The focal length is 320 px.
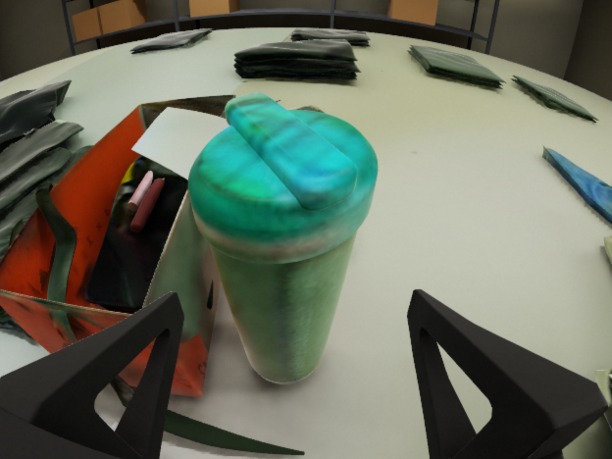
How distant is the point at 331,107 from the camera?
617 millimetres

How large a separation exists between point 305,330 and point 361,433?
0.11 metres

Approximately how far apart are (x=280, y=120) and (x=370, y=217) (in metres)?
0.26

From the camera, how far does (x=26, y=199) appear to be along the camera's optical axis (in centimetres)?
35.6

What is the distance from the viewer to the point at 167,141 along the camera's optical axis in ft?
0.73

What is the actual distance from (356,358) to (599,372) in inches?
9.84

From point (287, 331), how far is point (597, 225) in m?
0.56

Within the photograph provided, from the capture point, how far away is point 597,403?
35 millimetres

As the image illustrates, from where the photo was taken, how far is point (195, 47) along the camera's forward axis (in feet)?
3.86

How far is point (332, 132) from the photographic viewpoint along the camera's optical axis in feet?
0.43

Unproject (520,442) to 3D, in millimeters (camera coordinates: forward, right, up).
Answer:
(42, 43, -43)

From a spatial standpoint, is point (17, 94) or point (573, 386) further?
point (17, 94)

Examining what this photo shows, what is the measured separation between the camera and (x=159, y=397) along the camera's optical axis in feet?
0.30

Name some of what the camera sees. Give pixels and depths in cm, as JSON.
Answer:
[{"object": "dark green pouch", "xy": [13, 161], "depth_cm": 45.3}, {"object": "folded dark green garment", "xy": [271, 65], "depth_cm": 71.7}, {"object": "dark red rod", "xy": [159, 184], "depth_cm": 29.4}, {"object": "green strap", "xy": [66, 230], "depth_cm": 17.7}]

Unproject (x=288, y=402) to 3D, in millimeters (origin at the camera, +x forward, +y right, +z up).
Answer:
(216, -13, -132)

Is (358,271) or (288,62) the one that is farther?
(288,62)

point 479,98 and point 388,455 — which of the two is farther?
point 479,98

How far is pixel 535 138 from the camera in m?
0.60
